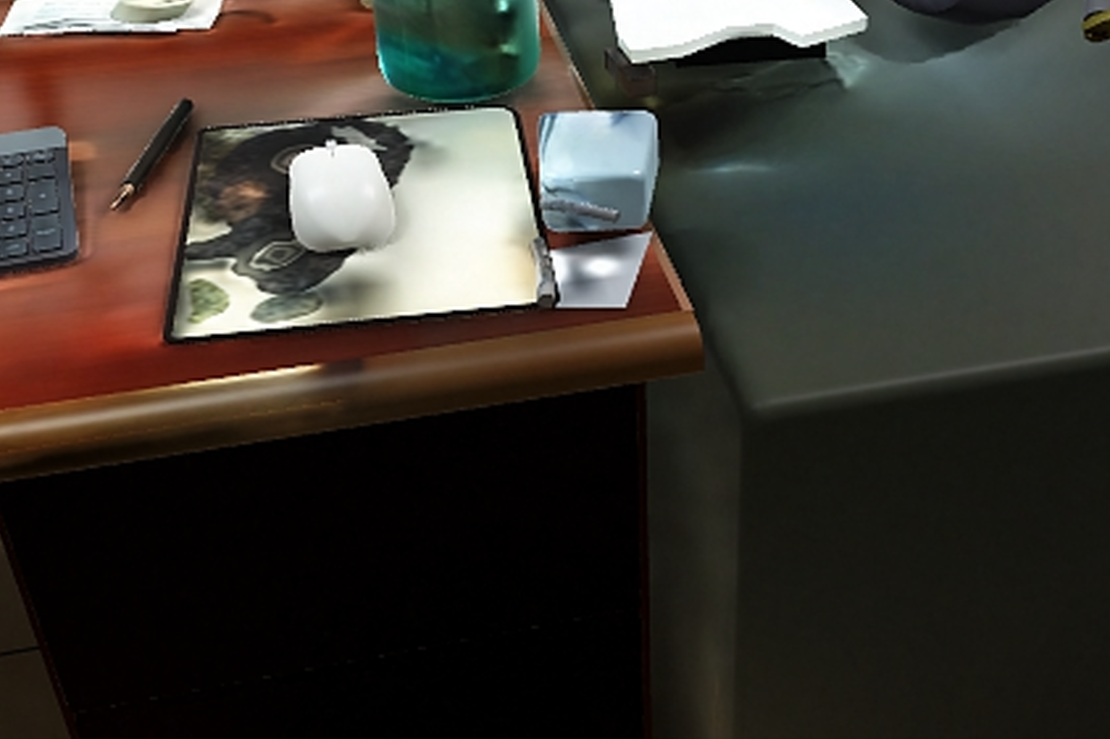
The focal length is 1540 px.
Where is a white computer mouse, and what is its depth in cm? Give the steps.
Location: (337, 177)
Edges: (289, 202), (388, 188)
Span in the image = sqrt((388 - 289)^2 + (202 - 188)^2) = 100 px
Actual span ≈ 5.6 cm
Distance from the camera = focal length * actual span / span in the image = 1540 * 5.6 / 100 = 86.2 cm
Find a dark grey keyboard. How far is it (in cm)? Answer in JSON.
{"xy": [14, 201], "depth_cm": 90.3}
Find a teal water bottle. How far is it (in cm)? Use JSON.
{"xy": [480, 9], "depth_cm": 99.7}
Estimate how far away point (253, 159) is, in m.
0.967
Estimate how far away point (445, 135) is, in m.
0.995
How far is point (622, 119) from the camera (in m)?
0.933
